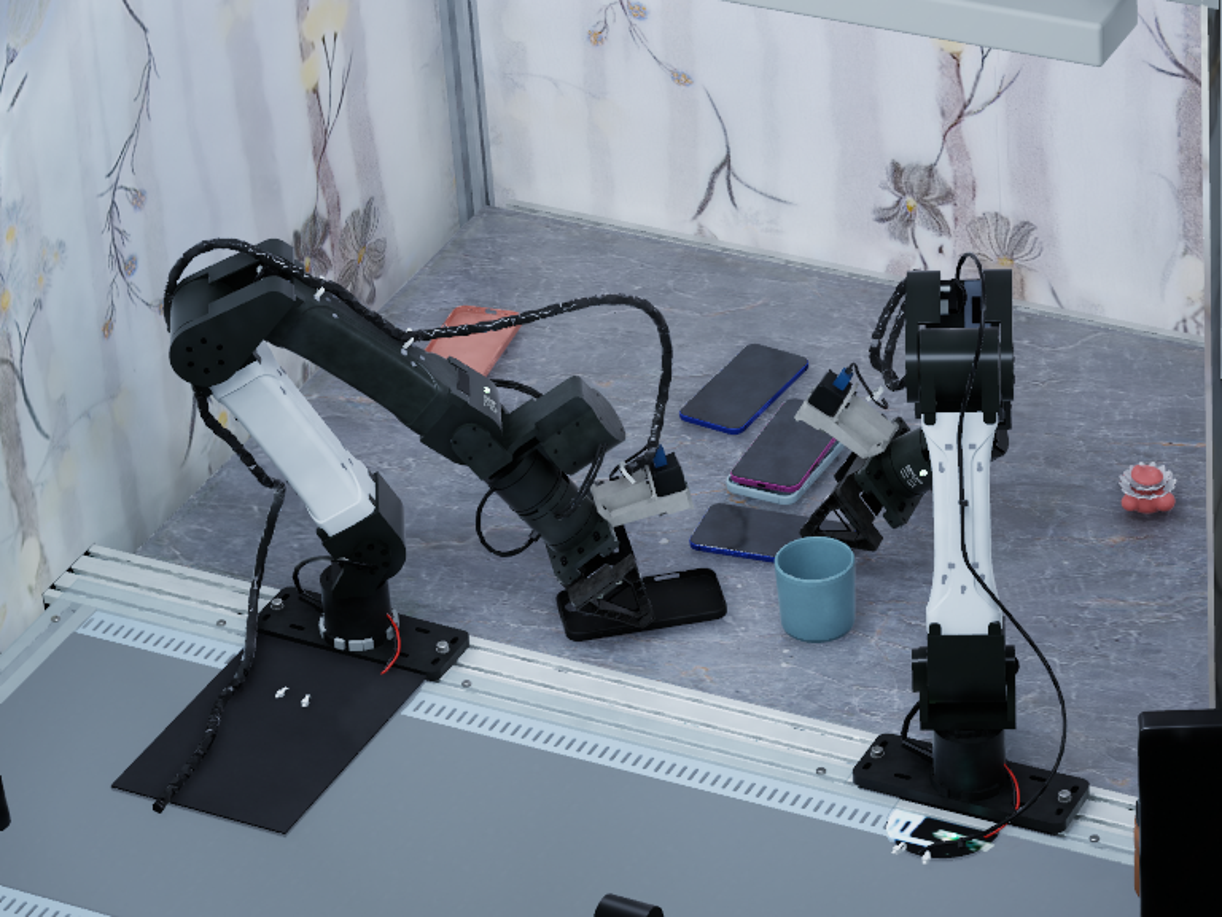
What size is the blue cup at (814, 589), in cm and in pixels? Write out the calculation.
Actual size: about 9.8 cm
Opposite edges: (814, 536), (814, 642)
Apparent size = 642 - 536 = 106 px
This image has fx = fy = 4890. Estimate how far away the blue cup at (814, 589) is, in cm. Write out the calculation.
Depth = focal length * actual size / apparent size = 4890 * 9.8 / 106 = 452.1 cm
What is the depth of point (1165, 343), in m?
4.83
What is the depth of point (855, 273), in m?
5.01
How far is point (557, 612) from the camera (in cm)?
451.5
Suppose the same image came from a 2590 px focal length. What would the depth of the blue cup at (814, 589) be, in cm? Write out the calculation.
Depth = focal length * actual size / apparent size = 2590 * 9.8 / 106 = 239.5 cm
